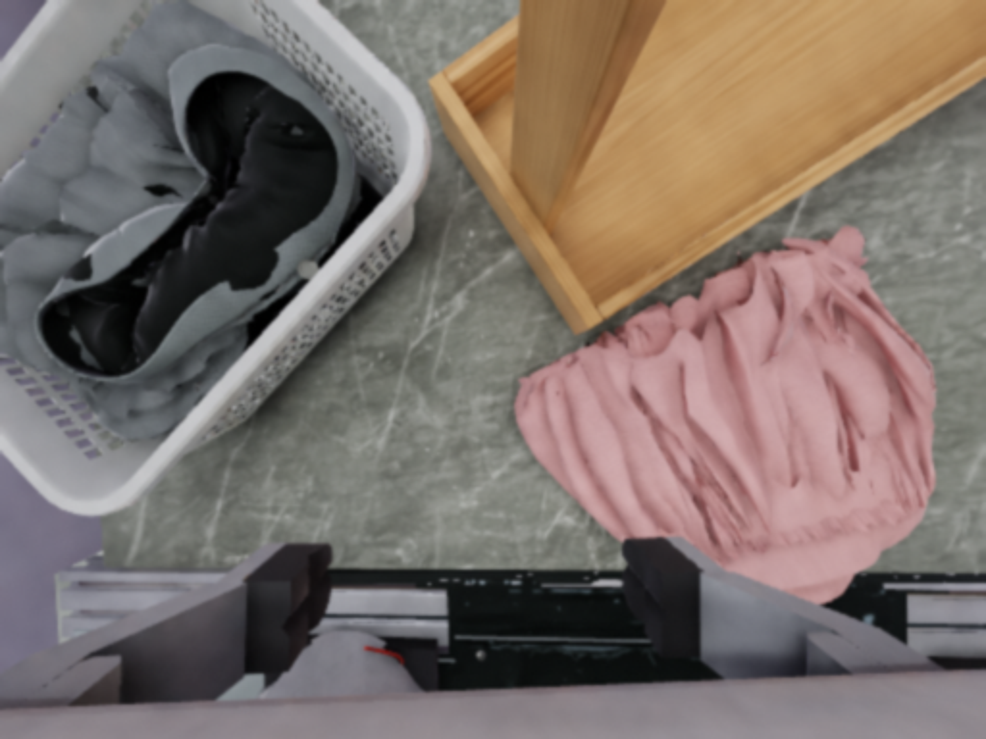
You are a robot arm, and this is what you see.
Input: Looking at the image, how far left or right of the fingertips is the pink skirt at (x=757, y=433)? Reply in plain English.
Output: 9.1 in right, approximately.
Input: How far must you still advance to be level with the pink skirt at (x=757, y=433)? Reply in plain English.
Output: 6.3 in ahead.
Input: To aim at the black grey garment at (x=178, y=287), where should the TCP go, across and up or down? Reply in plain English.
Output: About 8.1 in left and 4.4 in up.
Input: Is the spot at pixel (x=361, y=564) inside 20 in of the manipulator's finger tips?
Output: Yep.
